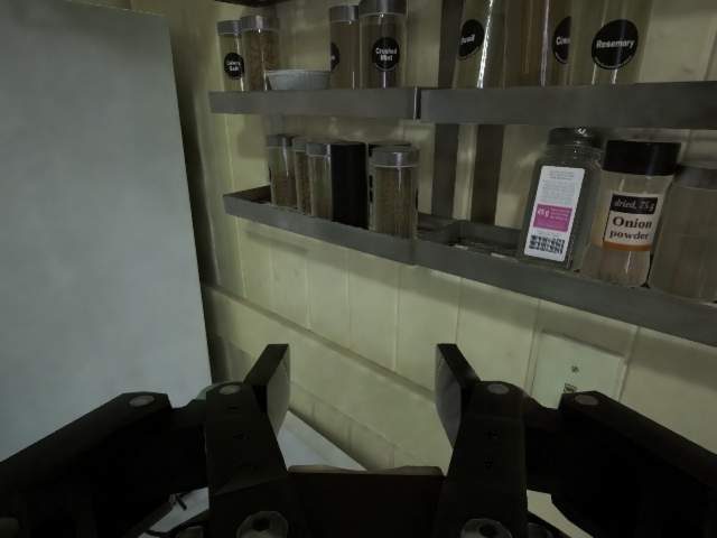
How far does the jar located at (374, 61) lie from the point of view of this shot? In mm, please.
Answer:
Roughly 406 mm from the viewpoint.
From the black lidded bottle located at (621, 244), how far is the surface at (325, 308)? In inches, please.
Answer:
About 16.2 in, straight-line.
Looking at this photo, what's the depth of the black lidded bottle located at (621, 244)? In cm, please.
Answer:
31.4 cm, roughly.
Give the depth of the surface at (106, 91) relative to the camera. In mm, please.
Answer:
About 571 mm.
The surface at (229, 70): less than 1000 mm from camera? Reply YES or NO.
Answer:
YES
